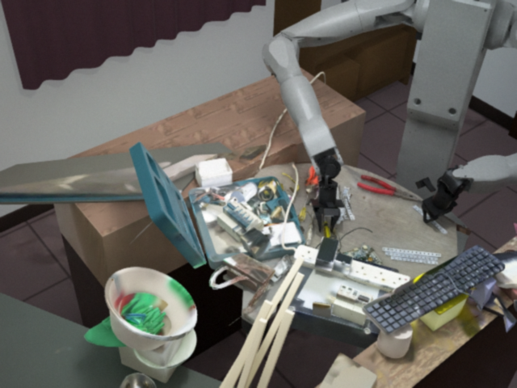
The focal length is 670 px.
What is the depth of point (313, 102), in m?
2.157
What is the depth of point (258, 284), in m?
1.984
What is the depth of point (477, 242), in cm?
350.4
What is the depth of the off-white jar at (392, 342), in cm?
178.7
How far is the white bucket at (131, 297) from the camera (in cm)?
186.9
